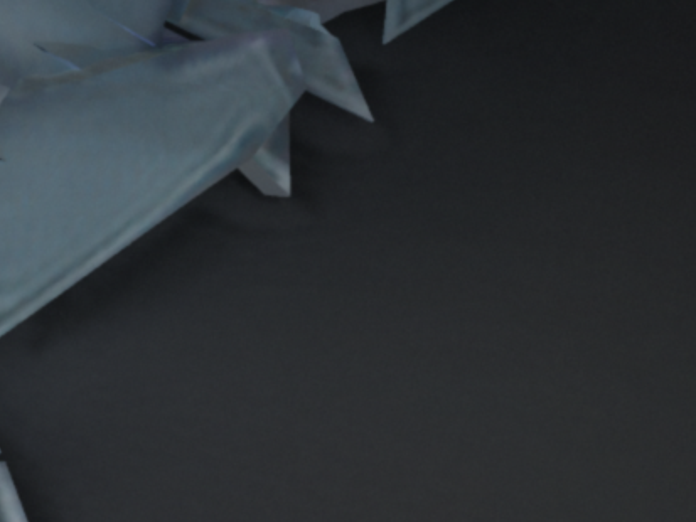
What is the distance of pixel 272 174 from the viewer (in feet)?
1.314

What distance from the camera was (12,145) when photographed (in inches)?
14.81

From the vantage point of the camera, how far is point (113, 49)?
38.8cm

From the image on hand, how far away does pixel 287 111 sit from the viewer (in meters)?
0.402

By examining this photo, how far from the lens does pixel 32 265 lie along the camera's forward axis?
38.7 centimetres

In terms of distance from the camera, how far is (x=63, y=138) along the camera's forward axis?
380mm

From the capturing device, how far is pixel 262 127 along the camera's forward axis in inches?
15.71

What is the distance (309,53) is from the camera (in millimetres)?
412

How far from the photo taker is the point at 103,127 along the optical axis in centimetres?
38.3
